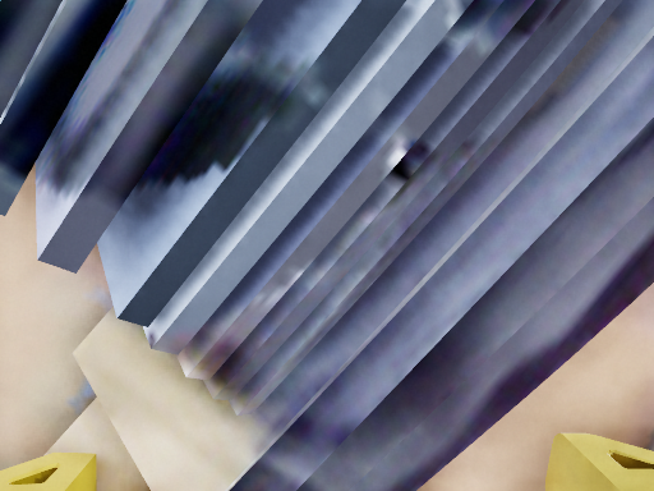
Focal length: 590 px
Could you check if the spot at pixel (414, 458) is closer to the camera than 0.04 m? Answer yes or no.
No
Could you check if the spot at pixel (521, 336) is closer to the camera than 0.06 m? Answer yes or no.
No
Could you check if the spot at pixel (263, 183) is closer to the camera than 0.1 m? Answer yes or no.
Yes
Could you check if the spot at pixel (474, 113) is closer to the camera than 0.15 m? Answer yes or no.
Yes
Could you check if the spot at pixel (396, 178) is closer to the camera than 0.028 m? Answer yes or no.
No
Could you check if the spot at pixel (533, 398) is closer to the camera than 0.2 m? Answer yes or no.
Yes
